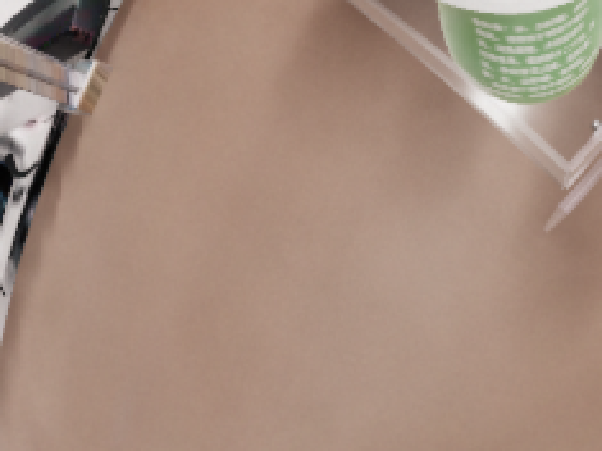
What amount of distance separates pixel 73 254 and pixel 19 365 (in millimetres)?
219

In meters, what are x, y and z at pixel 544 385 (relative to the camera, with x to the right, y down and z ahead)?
(0.148, 0.106, 0.249)

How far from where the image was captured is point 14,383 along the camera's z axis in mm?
548

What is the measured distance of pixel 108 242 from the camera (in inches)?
17.55

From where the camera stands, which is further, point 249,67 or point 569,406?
point 249,67

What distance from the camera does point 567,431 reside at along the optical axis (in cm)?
23.9

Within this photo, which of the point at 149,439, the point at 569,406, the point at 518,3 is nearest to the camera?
the point at 518,3

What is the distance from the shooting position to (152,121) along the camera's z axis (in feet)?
1.398

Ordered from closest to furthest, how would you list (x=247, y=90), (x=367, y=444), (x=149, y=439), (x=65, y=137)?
1. (x=367, y=444)
2. (x=247, y=90)
3. (x=149, y=439)
4. (x=65, y=137)

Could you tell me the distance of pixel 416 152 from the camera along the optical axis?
0.299 metres

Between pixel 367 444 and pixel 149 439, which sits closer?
pixel 367 444

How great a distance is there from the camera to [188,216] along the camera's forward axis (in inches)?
15.47

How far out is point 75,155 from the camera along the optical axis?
490 millimetres

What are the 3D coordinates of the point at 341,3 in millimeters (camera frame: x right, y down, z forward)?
(31, -175, 333)

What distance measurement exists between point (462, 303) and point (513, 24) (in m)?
0.226

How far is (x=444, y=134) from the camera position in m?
0.290

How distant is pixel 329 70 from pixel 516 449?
30.3 cm

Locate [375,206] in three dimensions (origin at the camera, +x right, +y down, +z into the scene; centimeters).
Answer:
(5.1, -1.3, 31.1)

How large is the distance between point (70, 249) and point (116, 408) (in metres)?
0.181

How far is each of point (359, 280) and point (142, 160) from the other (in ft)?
0.812

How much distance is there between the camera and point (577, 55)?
94mm

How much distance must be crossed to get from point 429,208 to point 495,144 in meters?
0.061

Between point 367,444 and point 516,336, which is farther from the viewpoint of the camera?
point 367,444
